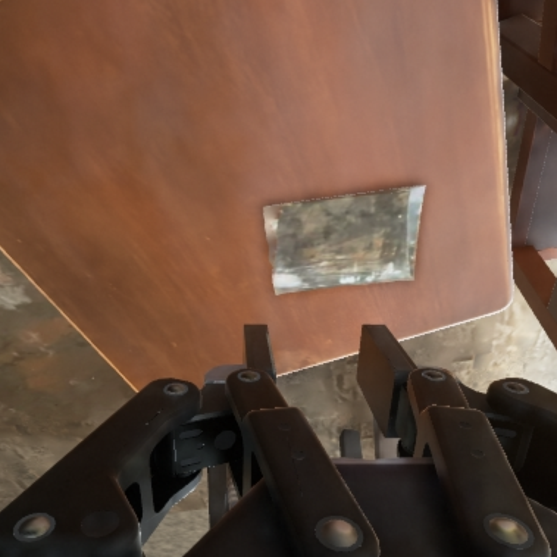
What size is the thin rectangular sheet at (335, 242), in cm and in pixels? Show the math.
Real span ~ 12.7 cm
Endpoints: (269, 251), (418, 232)
Span in pixels = sqrt((418 - 269)**2 + (251 - 232)**2) = 150 px
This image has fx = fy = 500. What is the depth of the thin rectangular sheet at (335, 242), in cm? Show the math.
Depth = focal length * real span / span in pixels = 500 * 12.7 / 150 = 42.3 cm
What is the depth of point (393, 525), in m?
0.084
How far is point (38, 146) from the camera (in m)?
0.361
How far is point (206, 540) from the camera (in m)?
0.081
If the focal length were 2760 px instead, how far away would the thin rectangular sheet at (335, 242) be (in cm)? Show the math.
Depth = focal length * real span / span in pixels = 2760 * 12.7 / 150 = 233.7 cm
